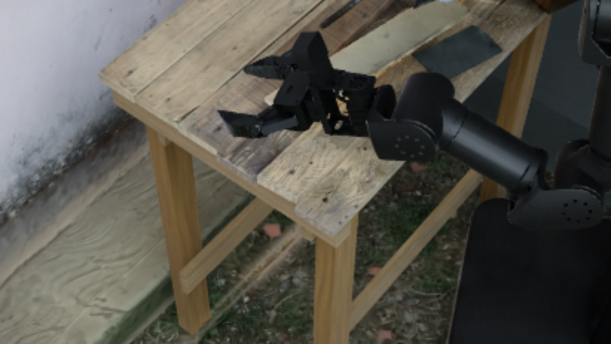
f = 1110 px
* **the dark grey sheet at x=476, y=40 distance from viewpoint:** 203 cm.
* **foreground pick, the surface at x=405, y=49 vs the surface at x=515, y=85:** The surface at x=405, y=49.
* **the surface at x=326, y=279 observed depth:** 206 cm.
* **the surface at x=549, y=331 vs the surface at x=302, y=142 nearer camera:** The surface at x=302, y=142.
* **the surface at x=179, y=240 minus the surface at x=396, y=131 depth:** 84 cm.
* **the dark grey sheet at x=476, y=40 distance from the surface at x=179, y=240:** 79 cm.
